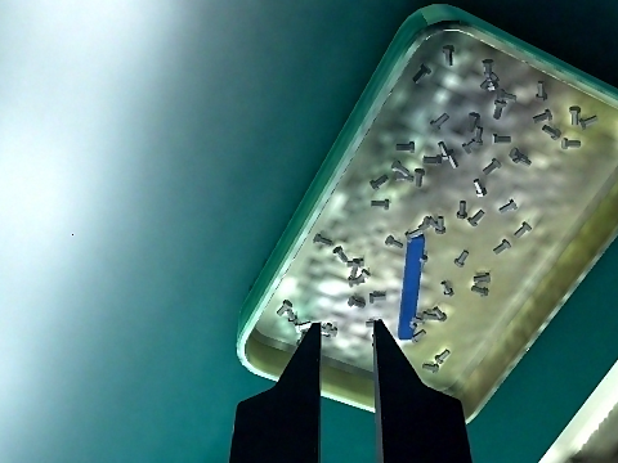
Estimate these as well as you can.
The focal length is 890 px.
How much distance separates the camera from the yellow-green screw tray near x=491, y=104? Reply in plain English.
=> The z-distance from the camera to the yellow-green screw tray near x=491, y=104 is 7.0 inches.
How far into the scene is the blue strip near x=403, y=333, counting from the camera? Reply in plain English.
=> The blue strip near x=403, y=333 lies at roughly 8.1 inches from the camera.
The blue strip near x=403, y=333 to the point at x=563, y=45, how far? Reply in plain English.
=> A string stretched from the blue strip near x=403, y=333 to the point at x=563, y=45 would measure 2.9 inches.
Which sits further from the lens, the point at x=547, y=319 or the point at x=515, y=455? Reply in plain English.
=> Of the point at x=515, y=455 and the point at x=547, y=319, the more remote from the camera is the point at x=515, y=455.
Would you say the point at x=335, y=373 or the point at x=563, y=45 is farther from the camera? Reply in plain English.
=> Comparing the point at x=335, y=373 with the point at x=563, y=45, the object at greater depth is the point at x=335, y=373.
i need the depth for the point at x=495, y=205
Reply in plain English.
=> From the lens, the point at x=495, y=205 is about 7.5 inches away.
In this picture, how far from the camera is the point at x=586, y=188? Reply in plain English.
=> Seen from the camera, the point at x=586, y=188 lies at a depth of 7.5 inches.
